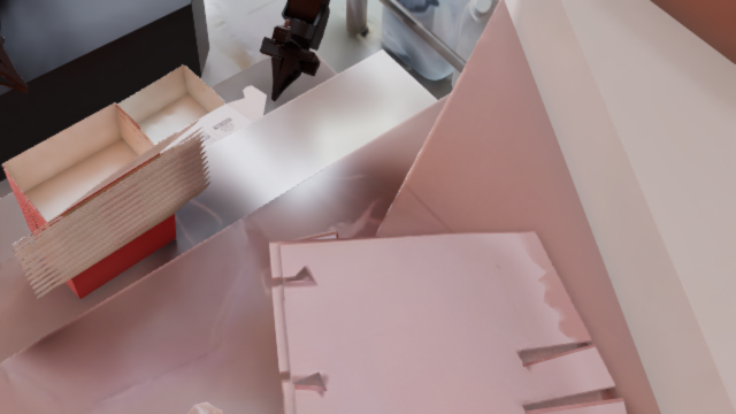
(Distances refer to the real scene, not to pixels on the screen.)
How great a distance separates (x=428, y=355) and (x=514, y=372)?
9.4 centimetres

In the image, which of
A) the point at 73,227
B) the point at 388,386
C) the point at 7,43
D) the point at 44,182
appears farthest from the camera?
the point at 7,43

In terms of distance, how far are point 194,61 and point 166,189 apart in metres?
0.78

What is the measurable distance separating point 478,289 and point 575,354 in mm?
129

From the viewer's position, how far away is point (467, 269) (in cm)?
116.9

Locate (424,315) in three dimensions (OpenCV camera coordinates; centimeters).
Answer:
(6.3, 12.0, 113.1)

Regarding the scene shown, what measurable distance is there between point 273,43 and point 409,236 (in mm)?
781

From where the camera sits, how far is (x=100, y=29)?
6.378ft

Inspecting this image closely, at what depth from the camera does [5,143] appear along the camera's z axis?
6.308 feet

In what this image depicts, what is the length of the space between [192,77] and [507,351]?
1.02 m

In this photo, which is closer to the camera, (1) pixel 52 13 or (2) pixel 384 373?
(2) pixel 384 373

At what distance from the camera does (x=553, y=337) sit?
1.12 metres

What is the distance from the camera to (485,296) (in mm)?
1149

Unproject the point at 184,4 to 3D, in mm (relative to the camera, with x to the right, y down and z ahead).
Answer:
(-358, -396, 1993)

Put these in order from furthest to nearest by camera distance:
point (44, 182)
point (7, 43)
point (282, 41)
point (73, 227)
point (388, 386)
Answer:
point (7, 43)
point (282, 41)
point (44, 182)
point (73, 227)
point (388, 386)

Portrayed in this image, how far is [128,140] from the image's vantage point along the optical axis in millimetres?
1477

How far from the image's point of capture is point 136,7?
1982 mm

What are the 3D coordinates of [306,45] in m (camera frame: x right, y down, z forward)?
(-0.113, -0.297, 1.881)

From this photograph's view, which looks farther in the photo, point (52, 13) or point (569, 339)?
point (52, 13)

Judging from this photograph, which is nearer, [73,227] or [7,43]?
[73,227]

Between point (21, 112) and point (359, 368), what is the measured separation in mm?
1082

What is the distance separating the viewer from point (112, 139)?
148.0 cm

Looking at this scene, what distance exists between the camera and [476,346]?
1111mm
